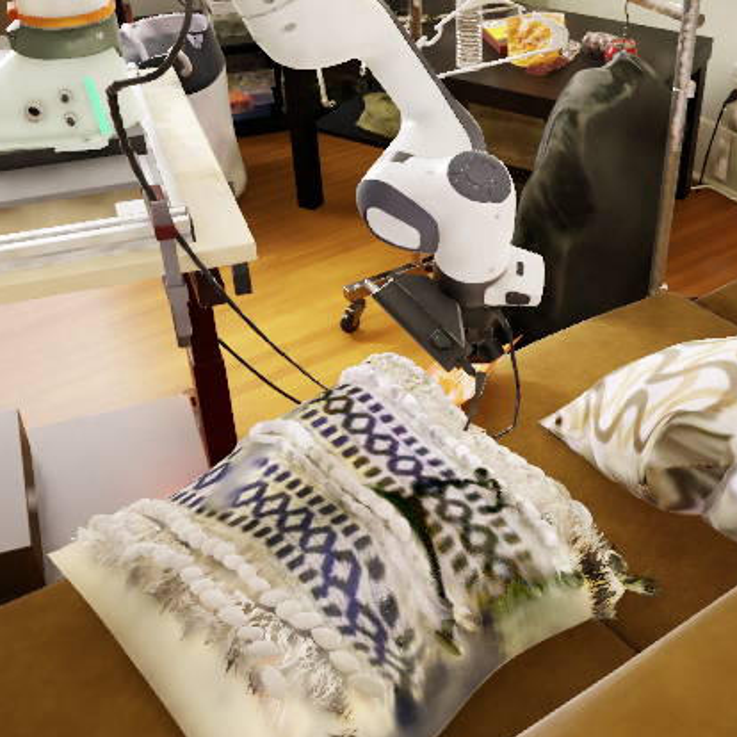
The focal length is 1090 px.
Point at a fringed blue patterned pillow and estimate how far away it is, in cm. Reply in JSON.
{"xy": [332, 656], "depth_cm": 98.9}
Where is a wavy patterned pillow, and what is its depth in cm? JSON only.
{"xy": [625, 422], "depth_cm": 122.3}
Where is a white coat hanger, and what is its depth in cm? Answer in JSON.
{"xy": [559, 38], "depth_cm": 210.6}
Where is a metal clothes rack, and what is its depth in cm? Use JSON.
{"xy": [682, 91], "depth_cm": 164.1}
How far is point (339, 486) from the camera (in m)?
1.15
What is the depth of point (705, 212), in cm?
291.1
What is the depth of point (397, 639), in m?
1.05
